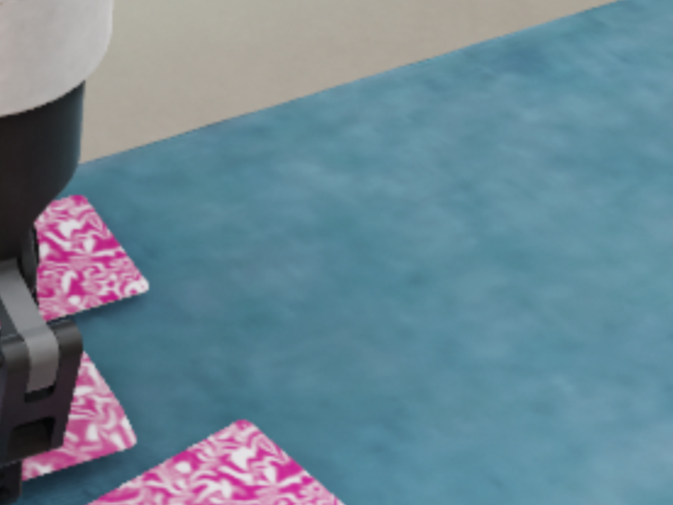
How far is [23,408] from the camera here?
30.21 inches

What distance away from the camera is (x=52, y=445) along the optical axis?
31.21 inches

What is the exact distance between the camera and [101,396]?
0.874 meters

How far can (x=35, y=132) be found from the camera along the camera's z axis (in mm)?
737

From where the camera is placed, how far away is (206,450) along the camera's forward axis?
0.872 meters

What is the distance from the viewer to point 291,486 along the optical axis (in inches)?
34.01

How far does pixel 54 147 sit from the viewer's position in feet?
2.456

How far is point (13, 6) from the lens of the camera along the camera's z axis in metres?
0.693
